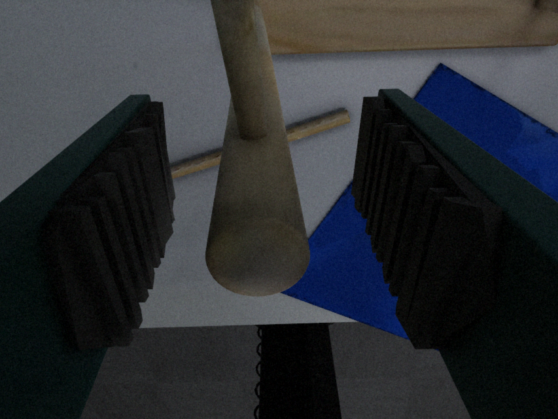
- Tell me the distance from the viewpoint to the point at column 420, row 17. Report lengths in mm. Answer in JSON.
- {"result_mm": 366}
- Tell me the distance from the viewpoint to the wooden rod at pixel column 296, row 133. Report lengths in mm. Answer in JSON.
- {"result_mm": 432}
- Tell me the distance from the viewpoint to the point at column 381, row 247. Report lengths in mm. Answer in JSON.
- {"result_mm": 64}
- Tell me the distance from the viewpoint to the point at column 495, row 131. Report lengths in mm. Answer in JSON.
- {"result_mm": 448}
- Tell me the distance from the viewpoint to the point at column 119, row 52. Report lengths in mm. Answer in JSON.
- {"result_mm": 390}
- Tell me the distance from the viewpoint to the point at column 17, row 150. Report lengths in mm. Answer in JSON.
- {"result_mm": 455}
